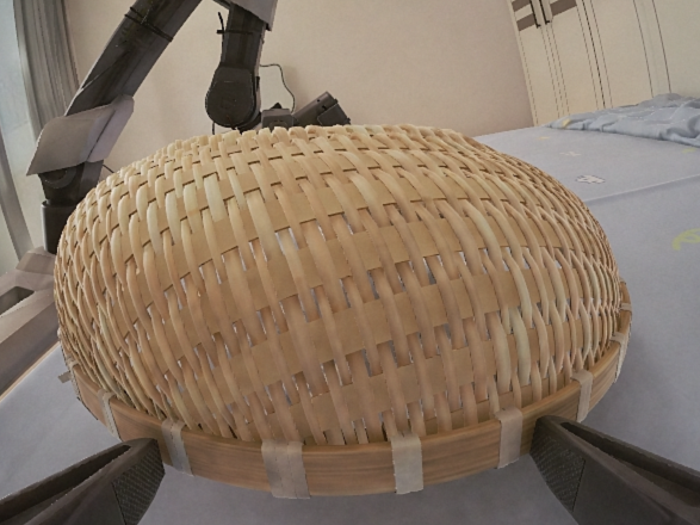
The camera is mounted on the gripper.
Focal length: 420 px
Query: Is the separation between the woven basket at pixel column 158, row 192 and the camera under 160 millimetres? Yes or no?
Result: Yes
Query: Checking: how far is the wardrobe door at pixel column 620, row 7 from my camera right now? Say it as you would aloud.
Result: One thousand one hundred thirty-eight millimetres
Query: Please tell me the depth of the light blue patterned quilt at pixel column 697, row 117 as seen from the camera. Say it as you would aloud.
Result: Five hundred forty-six millimetres
